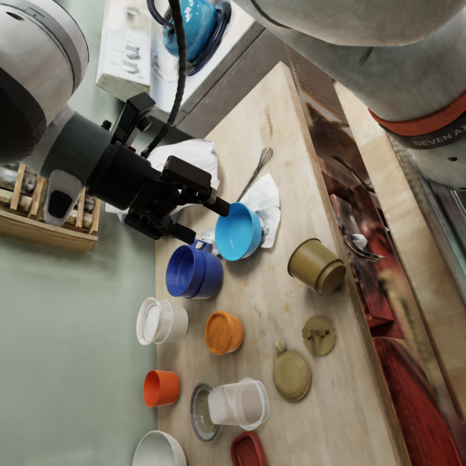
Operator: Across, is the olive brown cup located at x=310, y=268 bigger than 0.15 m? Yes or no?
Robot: no
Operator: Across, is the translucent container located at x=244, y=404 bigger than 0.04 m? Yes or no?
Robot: yes
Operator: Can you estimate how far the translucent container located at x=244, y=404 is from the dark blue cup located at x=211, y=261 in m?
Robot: 0.279
